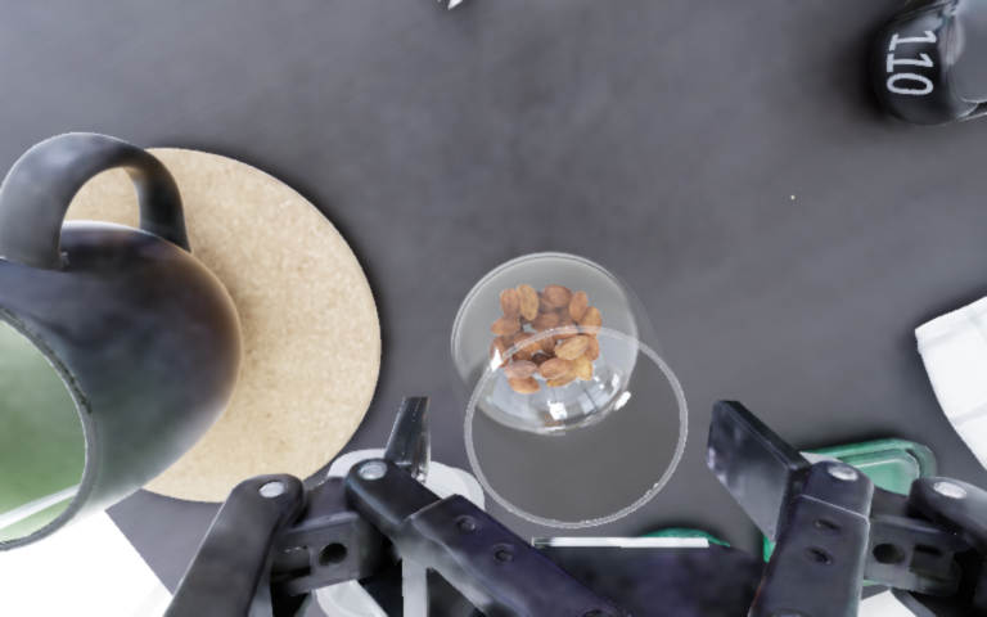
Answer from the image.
**How far is the clear glass container at <593, 467> in front of your fingers, counting only the direction they point, in centimeters?**
2.7

**What is the remaining forward travel for the fingers to reach the spot at pixel <43, 467>, in centimeters?**
3.6

**To grab the clear glass container at <593, 467>, do I steer left or right?**
right

**In the wrist cam, what up/down offset separates the end effector's pointing axis from the clear glass container at <593, 467>, in centimeters? Positive means down.**
+3.9

**What left-right and up-down translation of the end effector aligns it with the spot at pixel <904, 197>, leaving depth alone, in centimeters? Use signs: + is left and down.**
(-18.0, -6.3)

**What is the depth gap between the gripper fingertips and the spot at pixel <937, 192>, along the approach direction only, in centimeters?**
9.4

**How much approach distance remains between the fingertips and the spot at pixel <904, 197>, in centimeters?**
9.4

